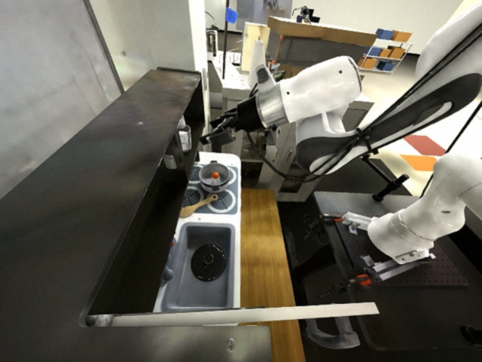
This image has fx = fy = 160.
Operator: For this image, determine the depth of the sink basin. [centimeters]
Robot: 49.2 cm
Operator: If you measured straight from the grey pot at (209, 169) to the sink basin at (215, 297) with a ruler, what would you get in centimeters?
Robot: 46.3 cm
Operator: Planning a pinch grasp: is the black pot lid at (212, 268) narrower than the 20 cm finger gap?
Robot: Yes
